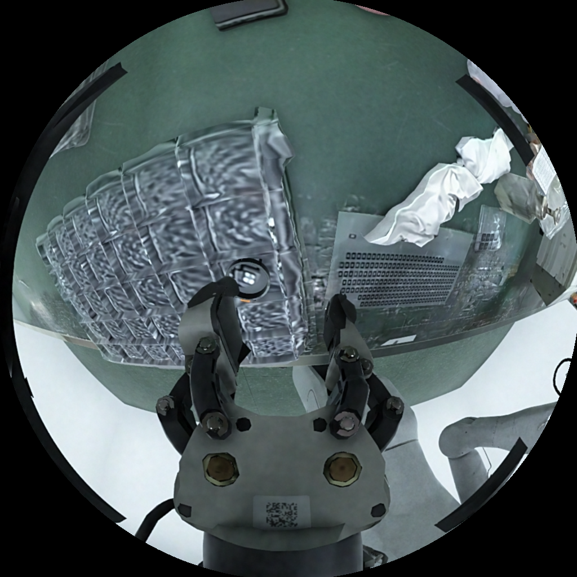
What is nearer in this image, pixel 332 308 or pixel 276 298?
pixel 332 308

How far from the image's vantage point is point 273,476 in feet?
0.139

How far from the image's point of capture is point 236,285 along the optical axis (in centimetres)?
9.8

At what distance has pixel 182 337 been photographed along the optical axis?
0.080 metres

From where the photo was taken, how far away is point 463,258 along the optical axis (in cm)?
22.5

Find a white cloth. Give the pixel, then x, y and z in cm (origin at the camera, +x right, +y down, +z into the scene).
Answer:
[425,204], at (15.3, -9.3, 17.4)

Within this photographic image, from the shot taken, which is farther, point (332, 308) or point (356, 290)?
point (356, 290)

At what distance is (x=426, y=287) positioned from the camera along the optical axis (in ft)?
0.832

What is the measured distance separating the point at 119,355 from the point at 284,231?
1.396 ft

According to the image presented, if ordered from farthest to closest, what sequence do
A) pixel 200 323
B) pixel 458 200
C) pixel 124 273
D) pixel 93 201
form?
pixel 124 273
pixel 458 200
pixel 93 201
pixel 200 323

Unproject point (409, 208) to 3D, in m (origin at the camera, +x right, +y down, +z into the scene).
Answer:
(0.130, -0.086, 0.176)

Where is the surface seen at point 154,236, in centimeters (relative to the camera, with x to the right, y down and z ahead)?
(-14.3, -5.6, 17.7)

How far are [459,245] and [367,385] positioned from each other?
28.4cm

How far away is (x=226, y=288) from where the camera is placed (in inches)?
3.75

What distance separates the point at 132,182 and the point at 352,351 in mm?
237

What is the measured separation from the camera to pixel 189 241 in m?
0.184

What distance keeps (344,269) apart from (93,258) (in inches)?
13.31

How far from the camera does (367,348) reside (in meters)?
0.094
